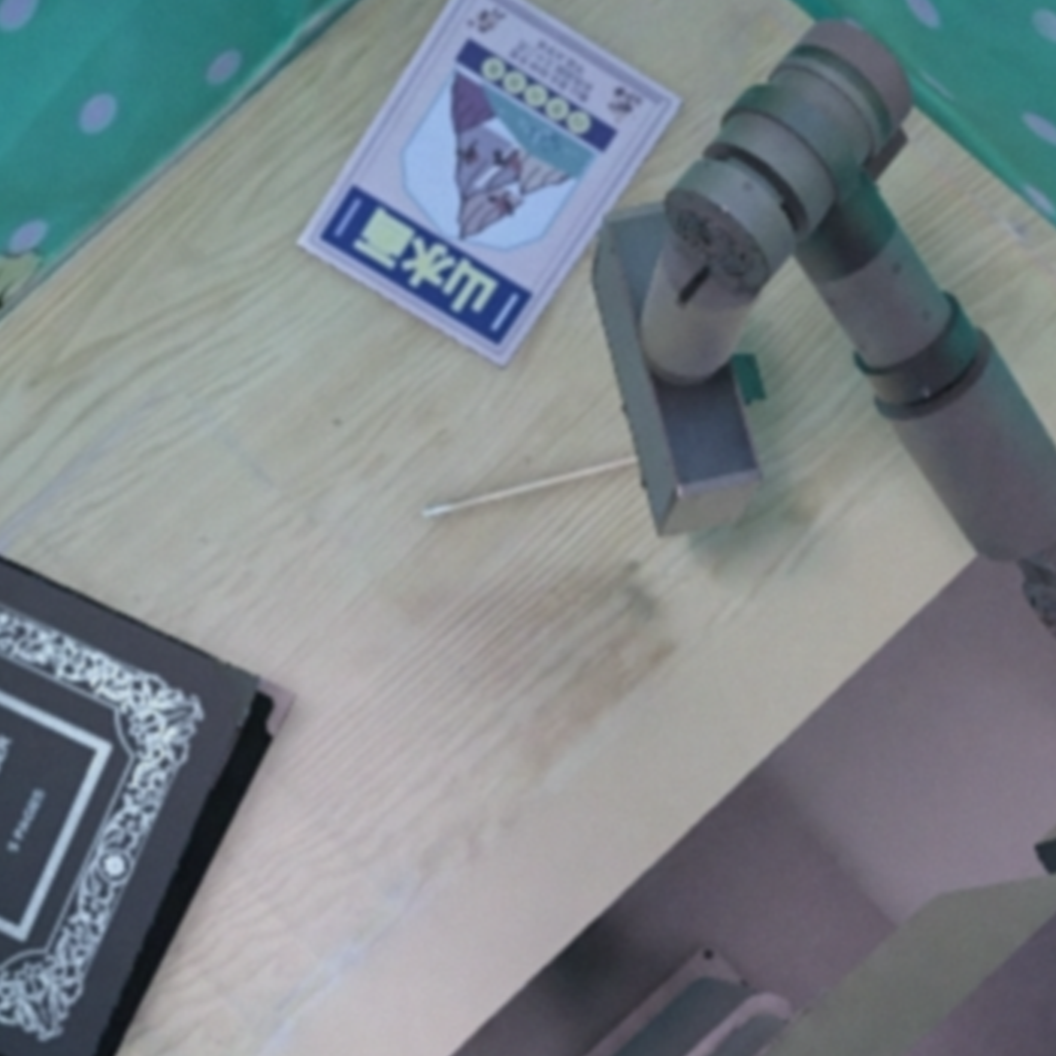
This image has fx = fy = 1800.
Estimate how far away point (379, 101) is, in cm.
112.0
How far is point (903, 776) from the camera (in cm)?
179.7
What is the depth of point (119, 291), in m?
1.107
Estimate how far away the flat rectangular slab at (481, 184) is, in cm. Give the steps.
Actual size ≈ 20.5 cm
Edges: (404, 308), (577, 33)
Apparent size = sqrt((577 - 404)^2 + (308 - 33)^2) = 325 px
Distance from the camera = focal length * actual size / apparent size = 1800 * 20.5 / 325 = 113.5 cm
